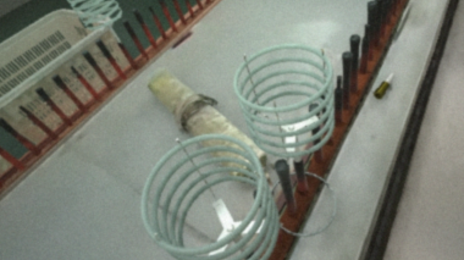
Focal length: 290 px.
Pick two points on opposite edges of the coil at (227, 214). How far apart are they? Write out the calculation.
Real span ≈ 13.6 cm
Opposite edges: (159, 161), (273, 250)
Span in the image = sqrt((273 - 159)^2 + (250 - 161)^2) = 145 px
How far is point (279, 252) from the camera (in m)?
0.44
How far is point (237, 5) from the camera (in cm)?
109.1
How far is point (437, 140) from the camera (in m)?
0.72
